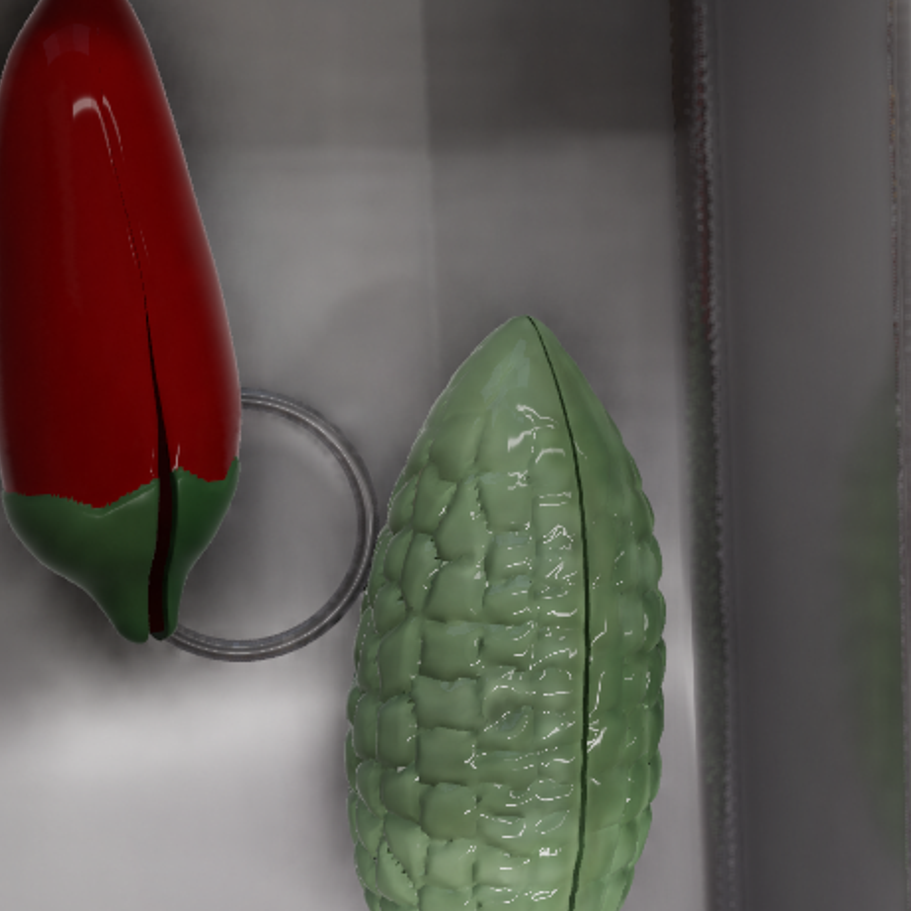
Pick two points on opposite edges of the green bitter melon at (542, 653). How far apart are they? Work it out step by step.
Real size: about 4.1 cm
Edge pixels: (353, 647), (665, 658)
Apparent size = sqrt((665 - 353)^2 + (658 - 647)^2) = 312 px
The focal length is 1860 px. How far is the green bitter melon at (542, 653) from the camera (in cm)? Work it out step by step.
Depth = focal length * real size / apparent size = 1860 * 4.1 / 312 = 24.4 cm
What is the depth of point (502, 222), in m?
0.266
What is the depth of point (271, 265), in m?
0.265
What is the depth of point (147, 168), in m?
0.238
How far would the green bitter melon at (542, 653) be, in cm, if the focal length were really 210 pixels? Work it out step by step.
Depth = focal length * real size / apparent size = 210 * 4.1 / 312 = 2.8 cm
